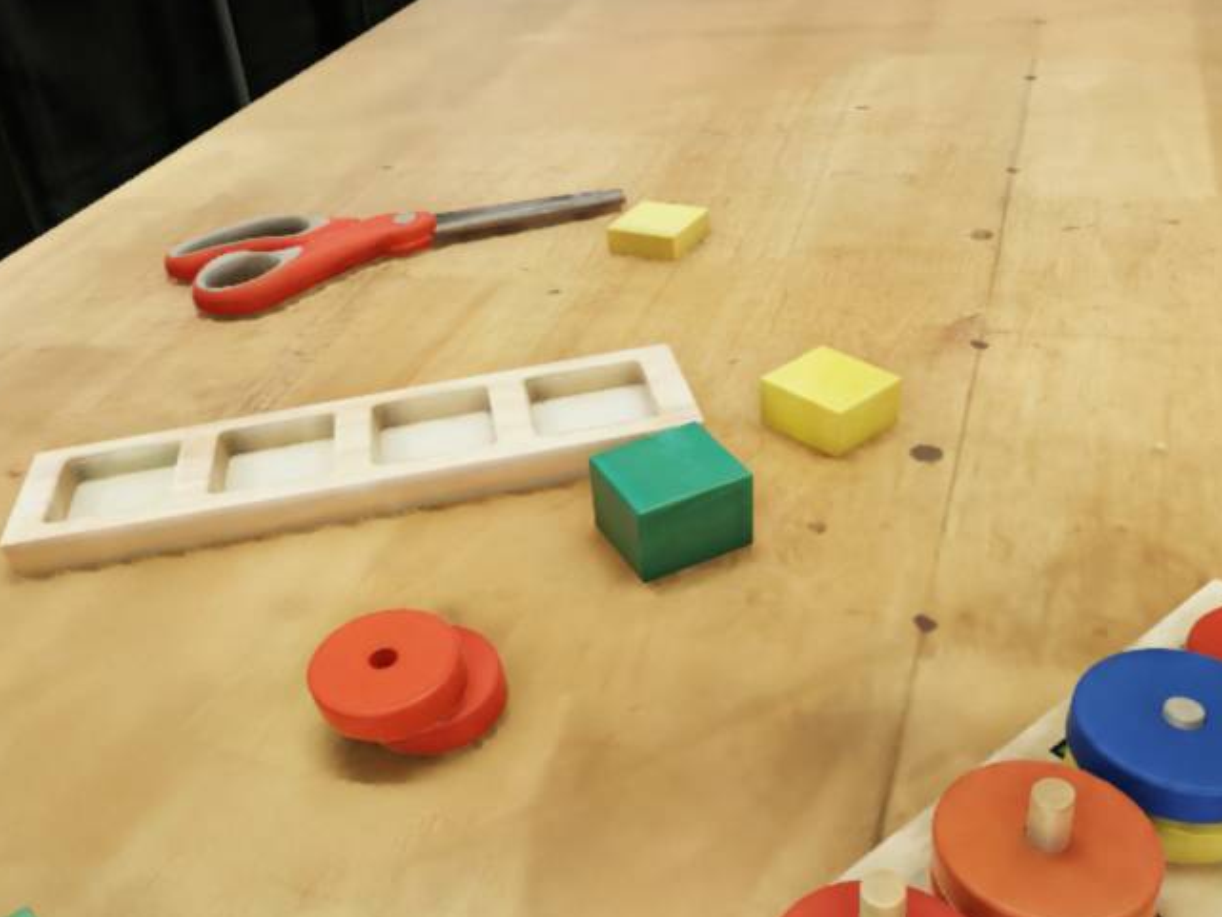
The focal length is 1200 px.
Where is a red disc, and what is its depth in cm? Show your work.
Location: (397, 654)
Endpoints: (314, 699), (462, 650)
Size in pixels = √((462 - 314)² + (699 - 650)²) = 156 px
True size ≈ 3.6 cm
Depth = focal length · true size / size in pixels = 1200 · 3.6 / 156 = 27.7 cm
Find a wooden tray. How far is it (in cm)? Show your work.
Location: (275, 487)
Endpoints: (9, 519), (693, 398)
Size in pixels = √((693 - 9)² + (519 - 398)²) = 695 px
True size ≈ 21.2 cm
Depth = focal length · true size / size in pixels = 1200 · 21.2 / 695 = 36.6 cm
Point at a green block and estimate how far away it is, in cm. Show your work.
Location: (702, 511)
Endpoints: (652, 434), (695, 564)
Size in pixels = √((695 - 652)² + (564 - 434)²) = 137 px
True size ≈ 3.9 cm
Depth = focal length · true size / size in pixels = 1200 · 3.9 / 137 = 34.2 cm
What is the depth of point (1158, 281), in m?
0.419
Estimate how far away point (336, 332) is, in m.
0.471
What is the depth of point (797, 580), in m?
0.315
